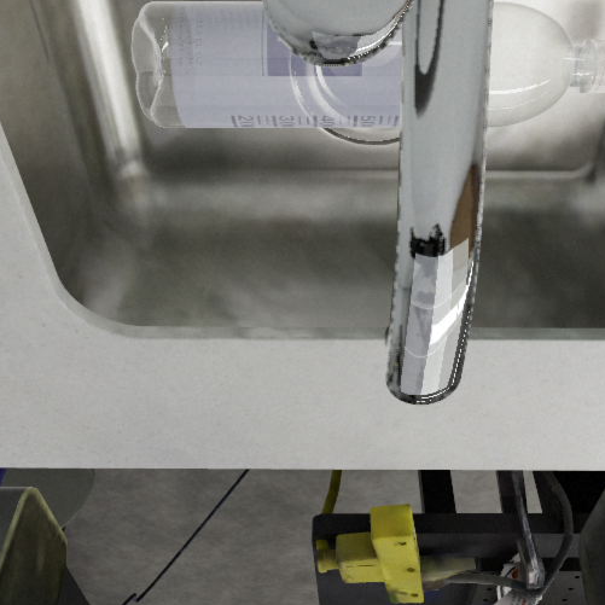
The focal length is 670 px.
> Which one is deeper in the image, the power splitter @ (394,545) or the tap lever @ (339,23)?
Options: the tap lever | the power splitter
the power splitter
> distance from camera to the tap spout @ (446,289)?
Options: 11.5 cm | 19.5 cm
19.5 cm
> Need the closer of the spot at (436,365) and the spot at (199,336) to the camera.
Options: the spot at (199,336) | the spot at (436,365)
the spot at (436,365)
> What distance is the spot at (442,332) from the camera at?
Options: 20.3 cm | 37.9 cm
20.3 cm
